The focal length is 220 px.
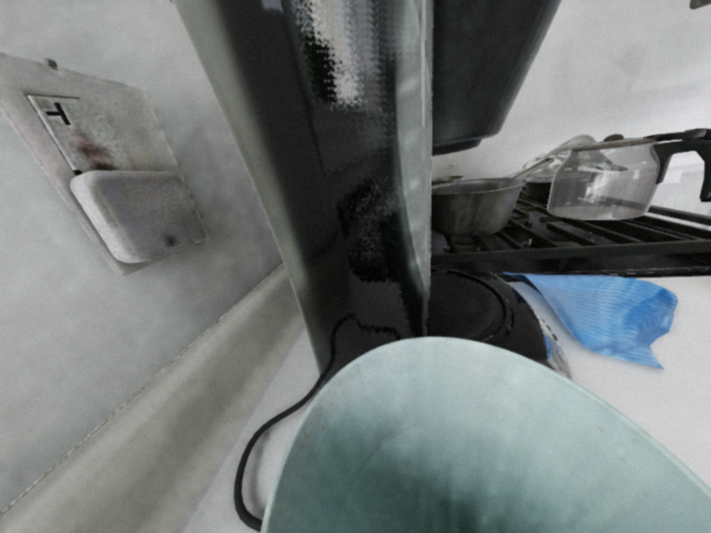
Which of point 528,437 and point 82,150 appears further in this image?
point 82,150

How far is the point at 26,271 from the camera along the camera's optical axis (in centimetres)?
11.8

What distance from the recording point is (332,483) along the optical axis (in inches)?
2.86

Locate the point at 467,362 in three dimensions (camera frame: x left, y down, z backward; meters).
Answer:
(-0.043, 0.036, -0.082)

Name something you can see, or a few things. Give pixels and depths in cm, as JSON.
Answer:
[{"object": "metal saucepan", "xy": [472, 210], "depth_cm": 39.4}, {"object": "black power cord", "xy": [247, 518], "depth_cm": 14.6}, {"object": "glass pot", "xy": [612, 163], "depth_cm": 37.9}, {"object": "blue cloth", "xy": [617, 314], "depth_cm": 25.0}, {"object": "plug-in adapter", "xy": [130, 200], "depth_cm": 13.3}, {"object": "stove grate", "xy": [627, 248], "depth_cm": 32.0}]

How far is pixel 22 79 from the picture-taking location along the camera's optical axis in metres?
0.110

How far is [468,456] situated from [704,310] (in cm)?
37.9

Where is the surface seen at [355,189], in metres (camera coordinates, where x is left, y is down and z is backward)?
(0.000, -0.045, -0.127)

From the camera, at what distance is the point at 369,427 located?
89mm

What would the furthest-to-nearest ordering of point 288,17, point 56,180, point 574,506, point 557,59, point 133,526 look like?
1. point 557,59
2. point 133,526
3. point 56,180
4. point 288,17
5. point 574,506

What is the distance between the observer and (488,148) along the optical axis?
95.0 cm

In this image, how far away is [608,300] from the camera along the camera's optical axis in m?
0.264

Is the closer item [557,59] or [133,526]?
[133,526]

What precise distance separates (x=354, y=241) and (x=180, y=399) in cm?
18.8

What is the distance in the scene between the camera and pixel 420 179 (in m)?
0.116

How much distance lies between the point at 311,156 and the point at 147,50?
19.1cm

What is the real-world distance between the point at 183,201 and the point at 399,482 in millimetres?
223

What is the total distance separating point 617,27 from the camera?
2.396 feet
